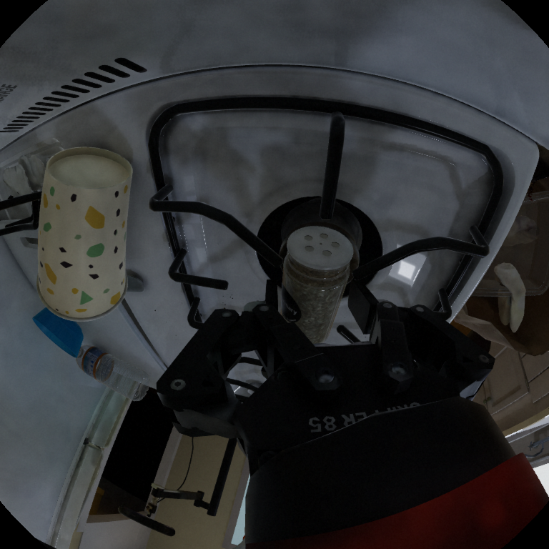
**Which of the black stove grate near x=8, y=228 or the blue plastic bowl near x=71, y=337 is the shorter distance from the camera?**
Closer: the black stove grate

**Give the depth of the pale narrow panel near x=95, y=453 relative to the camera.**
Estimated at 43.2 centimetres.

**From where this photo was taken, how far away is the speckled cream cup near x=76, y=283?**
It's 13.1 centimetres away.

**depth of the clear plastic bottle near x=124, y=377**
It's about 36.5 centimetres away.

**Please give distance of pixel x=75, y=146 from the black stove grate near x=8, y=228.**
roughly 11.7 centimetres

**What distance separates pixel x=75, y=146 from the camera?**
13.3 centimetres or so.

